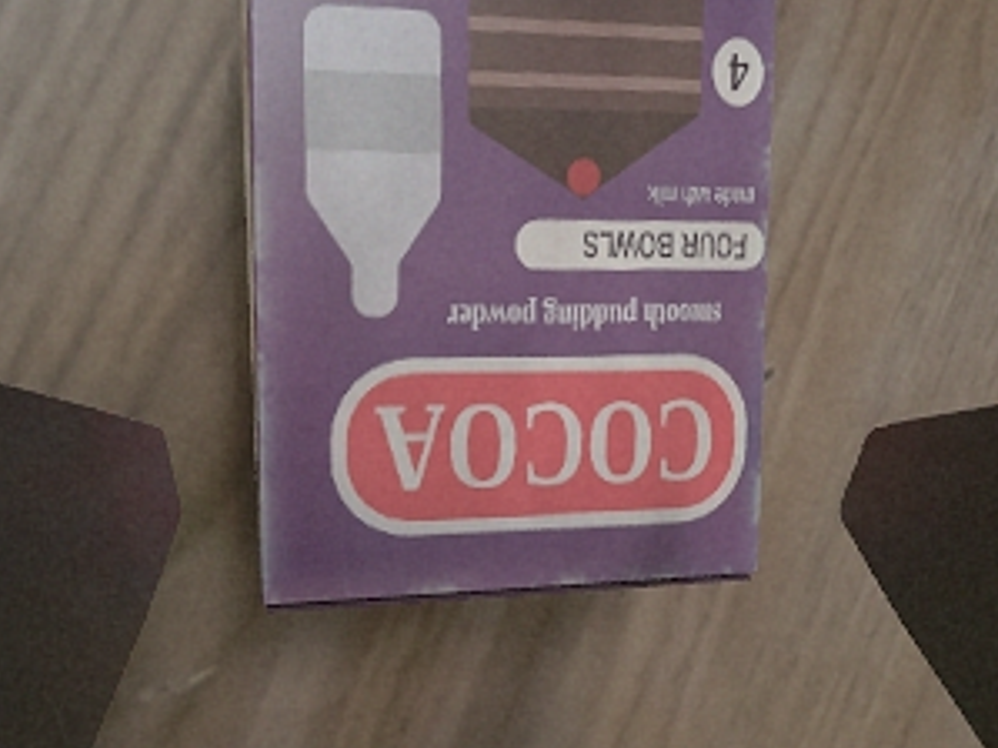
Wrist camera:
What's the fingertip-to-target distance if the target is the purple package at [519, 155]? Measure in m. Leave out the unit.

0.047

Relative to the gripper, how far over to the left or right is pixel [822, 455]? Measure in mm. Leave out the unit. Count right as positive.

+73

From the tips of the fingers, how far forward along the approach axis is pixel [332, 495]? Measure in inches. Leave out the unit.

0.7

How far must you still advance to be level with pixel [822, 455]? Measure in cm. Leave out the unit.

6.8

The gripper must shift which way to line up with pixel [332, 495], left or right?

left

